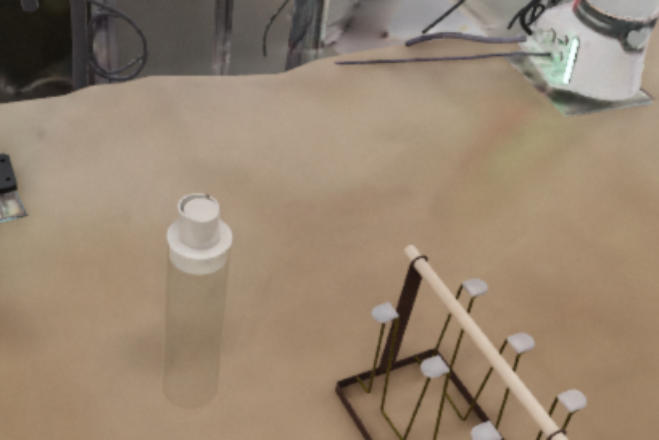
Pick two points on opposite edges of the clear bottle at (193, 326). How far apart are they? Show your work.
True size: about 5.7 cm
Edges: (164, 325), (223, 327)
Size in the image = sqrt((223 - 164)^2 + (327 - 325)^2) = 59 px
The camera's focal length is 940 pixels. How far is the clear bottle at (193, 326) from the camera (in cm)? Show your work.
Depth = focal length * true size / size in the image = 940 * 5.7 / 59 = 90.8 cm
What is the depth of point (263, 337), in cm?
106.1
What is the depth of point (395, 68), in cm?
152.0
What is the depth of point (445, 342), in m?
1.079
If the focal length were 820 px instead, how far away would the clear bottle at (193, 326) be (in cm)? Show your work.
Depth = focal length * true size / size in the image = 820 * 5.7 / 59 = 79.2 cm
